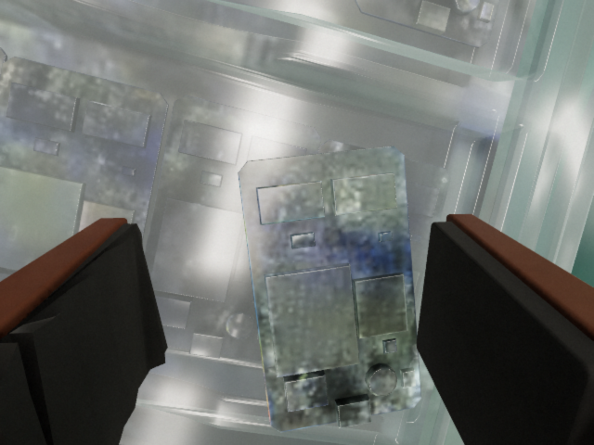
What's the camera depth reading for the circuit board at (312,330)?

The circuit board at (312,330) sits about 8.2 centimetres away.

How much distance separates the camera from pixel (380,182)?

Somewhere near 8.0 centimetres.

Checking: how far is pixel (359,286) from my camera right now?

Roughly 8.3 centimetres from the viewpoint.

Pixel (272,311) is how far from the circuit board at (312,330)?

My estimate is 1.0 centimetres.

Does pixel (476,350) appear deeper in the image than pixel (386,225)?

No.

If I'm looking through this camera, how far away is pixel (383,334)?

Close to 8.5 centimetres.

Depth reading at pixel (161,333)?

6.8 centimetres.

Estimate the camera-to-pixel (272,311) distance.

About 8.0 centimetres from the camera.

